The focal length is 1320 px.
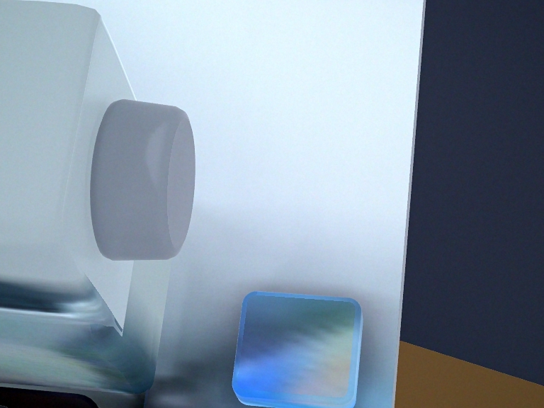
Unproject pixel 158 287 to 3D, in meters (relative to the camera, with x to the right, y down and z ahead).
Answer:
(-0.065, 0.048, 0.756)

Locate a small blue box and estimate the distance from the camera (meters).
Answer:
(276, 365), 0.730 meters

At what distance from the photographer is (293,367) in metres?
0.73

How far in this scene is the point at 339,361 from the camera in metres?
0.73

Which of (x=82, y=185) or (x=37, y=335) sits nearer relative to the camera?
(x=82, y=185)

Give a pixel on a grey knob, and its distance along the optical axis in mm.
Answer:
(131, 192), 590 mm

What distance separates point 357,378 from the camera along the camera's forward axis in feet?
2.43

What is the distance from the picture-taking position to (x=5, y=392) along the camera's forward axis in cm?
75.0

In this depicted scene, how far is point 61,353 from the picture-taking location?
2.245ft

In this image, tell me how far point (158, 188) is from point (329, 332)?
184mm

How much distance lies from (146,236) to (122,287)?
0.08m

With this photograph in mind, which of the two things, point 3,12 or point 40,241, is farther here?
point 3,12

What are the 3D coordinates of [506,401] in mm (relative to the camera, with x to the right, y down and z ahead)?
(203, 171, 1141)

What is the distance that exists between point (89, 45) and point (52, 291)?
0.12 meters

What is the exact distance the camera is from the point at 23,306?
0.64 m

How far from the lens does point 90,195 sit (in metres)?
0.59

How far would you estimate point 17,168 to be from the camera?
567 mm

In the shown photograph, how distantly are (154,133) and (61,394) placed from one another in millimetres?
216

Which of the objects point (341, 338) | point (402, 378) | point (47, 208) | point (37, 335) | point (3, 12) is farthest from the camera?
point (402, 378)
